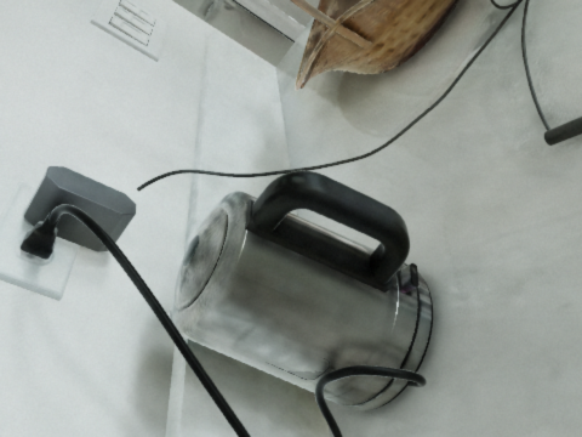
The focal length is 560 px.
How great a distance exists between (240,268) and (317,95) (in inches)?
22.34

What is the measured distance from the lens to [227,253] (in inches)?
15.60

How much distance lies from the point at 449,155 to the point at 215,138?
358 mm

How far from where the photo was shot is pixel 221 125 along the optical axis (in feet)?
2.69

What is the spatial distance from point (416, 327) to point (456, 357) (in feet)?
0.13

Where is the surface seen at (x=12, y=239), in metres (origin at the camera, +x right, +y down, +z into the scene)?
(-0.237, 0.018, 0.479)

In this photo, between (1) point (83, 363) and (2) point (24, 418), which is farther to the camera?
(1) point (83, 363)

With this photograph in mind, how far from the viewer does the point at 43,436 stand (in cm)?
38.7

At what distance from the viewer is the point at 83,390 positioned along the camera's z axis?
1.405 ft

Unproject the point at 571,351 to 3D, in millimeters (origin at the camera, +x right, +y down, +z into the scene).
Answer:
(179, 84, 349)

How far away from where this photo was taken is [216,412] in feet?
1.49

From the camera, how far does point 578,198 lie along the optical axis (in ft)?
1.29

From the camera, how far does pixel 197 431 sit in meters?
0.43

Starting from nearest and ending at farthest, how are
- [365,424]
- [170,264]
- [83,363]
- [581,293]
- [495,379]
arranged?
[581,293] → [495,379] → [83,363] → [365,424] → [170,264]

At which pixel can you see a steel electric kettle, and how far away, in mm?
(332, 288), 419 mm

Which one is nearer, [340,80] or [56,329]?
[56,329]

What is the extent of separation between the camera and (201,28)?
1129mm

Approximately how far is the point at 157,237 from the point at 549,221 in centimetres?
38.9
